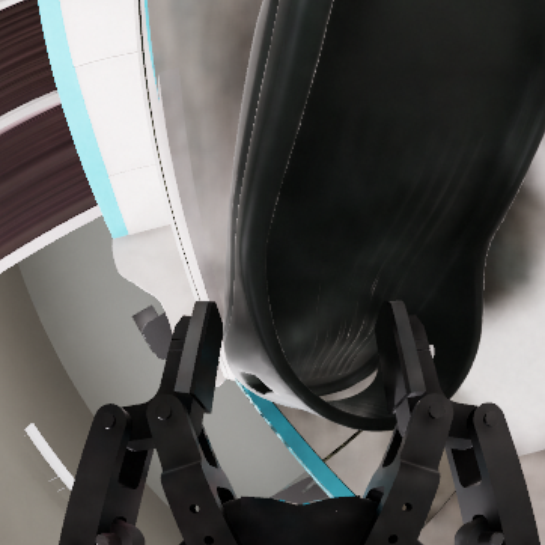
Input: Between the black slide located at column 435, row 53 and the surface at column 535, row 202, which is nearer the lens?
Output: the black slide located at column 435, row 53
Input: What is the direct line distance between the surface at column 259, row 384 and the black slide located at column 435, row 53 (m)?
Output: 0.168 metres
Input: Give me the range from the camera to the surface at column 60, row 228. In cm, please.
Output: 94.0 centimetres
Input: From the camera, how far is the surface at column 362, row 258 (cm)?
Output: 11.2 centimetres
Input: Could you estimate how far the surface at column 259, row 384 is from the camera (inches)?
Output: 6.6 inches
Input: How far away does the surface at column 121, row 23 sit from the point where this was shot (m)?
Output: 0.168 metres
